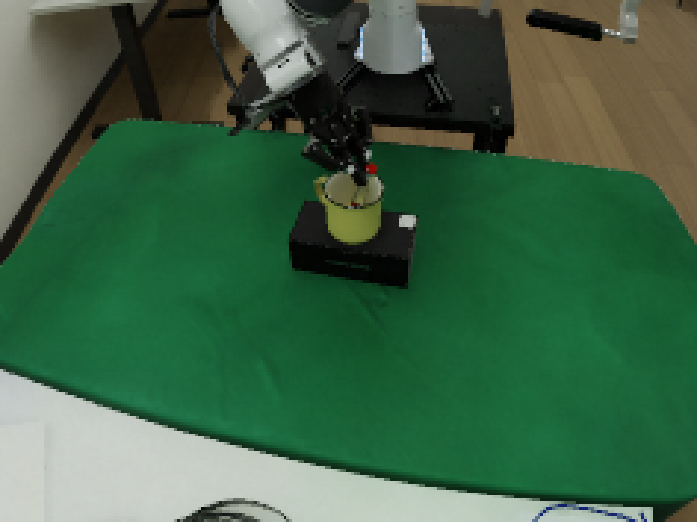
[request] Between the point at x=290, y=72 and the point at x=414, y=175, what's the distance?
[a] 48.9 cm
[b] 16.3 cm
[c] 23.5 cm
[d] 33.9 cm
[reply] [a]
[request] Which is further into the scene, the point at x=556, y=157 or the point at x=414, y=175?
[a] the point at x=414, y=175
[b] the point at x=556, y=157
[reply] [b]
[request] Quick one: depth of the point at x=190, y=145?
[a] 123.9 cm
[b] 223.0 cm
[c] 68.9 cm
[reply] [a]
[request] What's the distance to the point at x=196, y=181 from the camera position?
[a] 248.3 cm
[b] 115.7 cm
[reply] [b]
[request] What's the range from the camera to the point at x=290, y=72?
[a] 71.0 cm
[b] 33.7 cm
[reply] [a]
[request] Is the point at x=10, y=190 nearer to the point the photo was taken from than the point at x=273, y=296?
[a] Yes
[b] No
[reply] [b]
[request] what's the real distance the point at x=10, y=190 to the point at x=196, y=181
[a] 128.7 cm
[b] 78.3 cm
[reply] [a]
